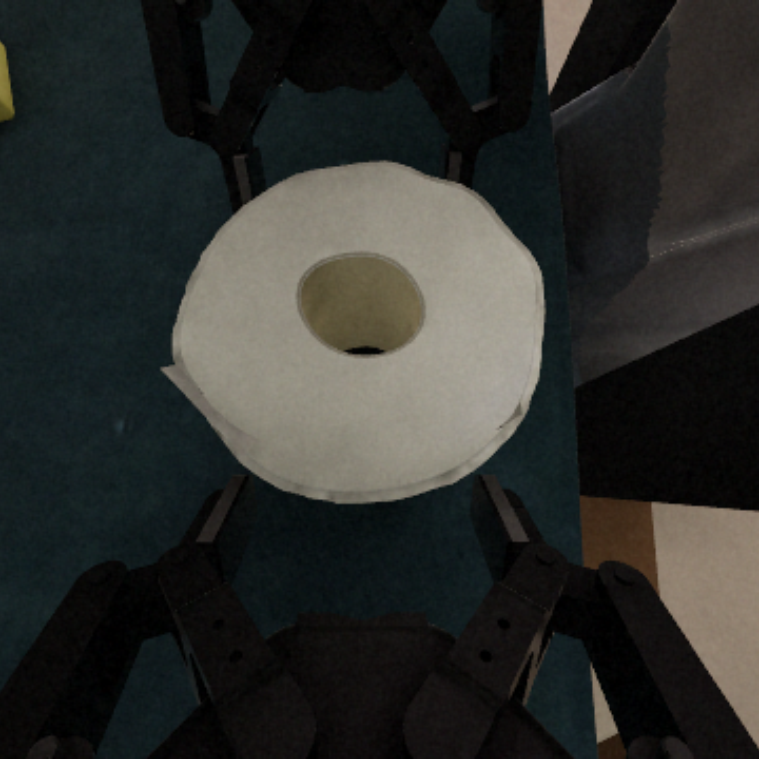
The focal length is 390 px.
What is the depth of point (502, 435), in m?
0.128
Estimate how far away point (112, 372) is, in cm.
23.5
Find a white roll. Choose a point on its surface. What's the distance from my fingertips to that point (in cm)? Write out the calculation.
Where the fingertips would meet: at (363, 487), depth ≈ 15.9 cm
White roll: at (319, 287), depth ≈ 15.2 cm
Forward = object depth - fingertip depth = 15.2 - 15.9 = -0.7 cm
Right of the fingertips ≈ -1.7 cm
Down from the fingertips ≈ -7.9 cm
Total distance = √(forward² + right² + down²) = √((-0.7)² + (-1.7)² + (-7.9)²) = 8.1 cm
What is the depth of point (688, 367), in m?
0.333
